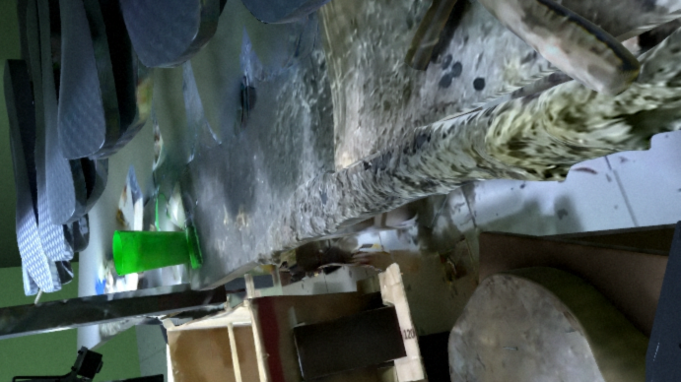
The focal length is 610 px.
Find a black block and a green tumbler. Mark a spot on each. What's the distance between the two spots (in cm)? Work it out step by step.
Black block: at (332, 340), depth: about 87.2 cm
Green tumbler: at (155, 250), depth: about 95.4 cm
Gap in the image plane: about 29.8 cm
Depth gap = 95.4 - 87.2 = 8.2 cm
Total distance = sqrt(gap in the image plane^2 + depth gap^2) = sqrt(29.8^2 + 8.2^2) = 30.9 cm
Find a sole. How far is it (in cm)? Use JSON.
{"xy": [78, 125], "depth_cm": 34.6}
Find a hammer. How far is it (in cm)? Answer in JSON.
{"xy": [595, 71], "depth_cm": 32.4}
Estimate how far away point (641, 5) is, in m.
0.332
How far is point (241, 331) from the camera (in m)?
1.261
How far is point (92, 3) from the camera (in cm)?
31.8
